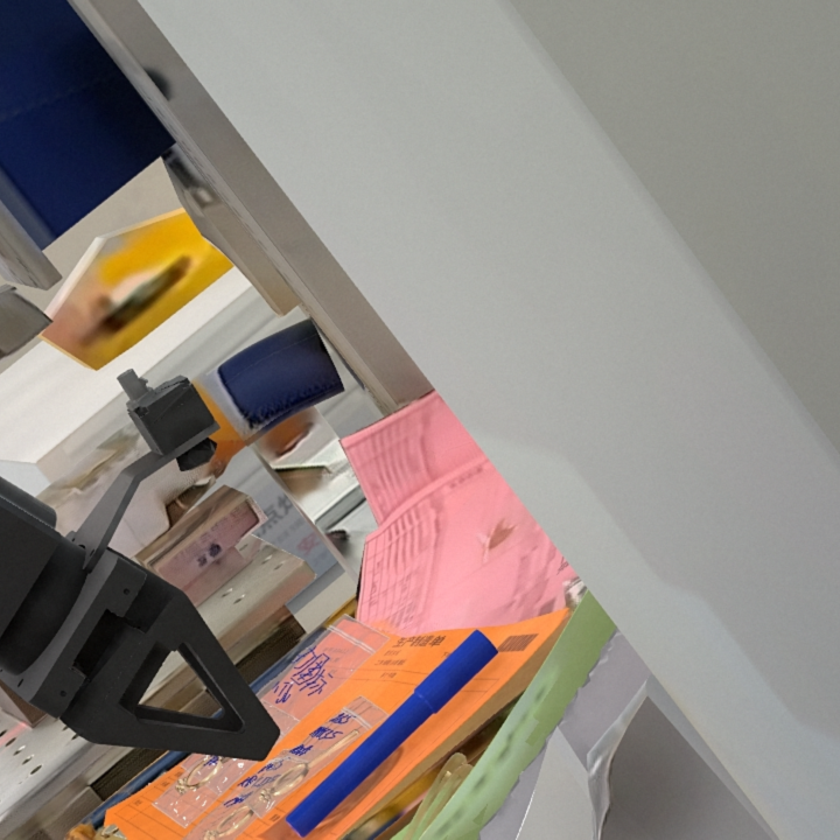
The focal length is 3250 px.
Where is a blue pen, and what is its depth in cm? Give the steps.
Pixel: (376, 744)
Endpoints: (292, 829), (488, 639)
Size in pixels = sqrt((488 - 292)**2 + (829 - 639)**2) = 273 px
Real size ~ 11.0 cm
Distance = focal length * real size / size in pixels = 3250 * 11.0 / 273 = 131.0 cm
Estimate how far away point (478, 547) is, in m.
1.49
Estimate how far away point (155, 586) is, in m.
1.26
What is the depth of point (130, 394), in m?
1.28
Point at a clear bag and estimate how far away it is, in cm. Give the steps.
Pixel: (306, 690)
Endpoints: (276, 710), (367, 625)
Size in pixels = sqrt((367 - 276)**2 + (710 - 625)**2) = 125 px
Real size ~ 5.7 cm
Distance = focal length * real size / size in pixels = 3250 * 5.7 / 125 = 148.2 cm
